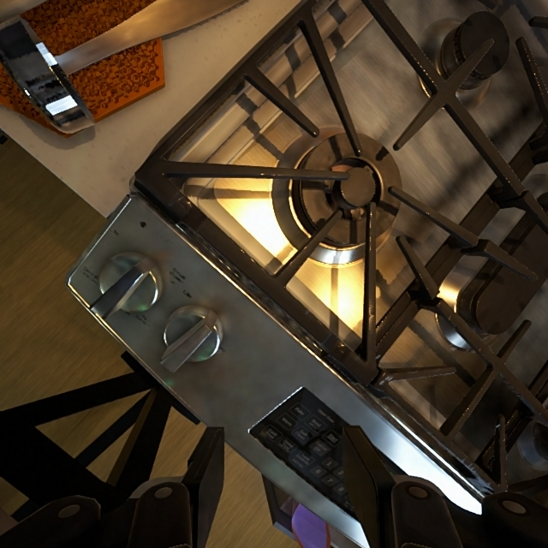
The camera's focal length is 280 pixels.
* **the spot at (413, 215) observed depth (cm):** 35.4
* **the shiny rounded utensil near (20, 62)–the range knob near (201, 330) distance (cm):** 20.7
* **the spot at (333, 60) vs the shiny rounded utensil near (20, 62) farther:** spot at (333, 60)
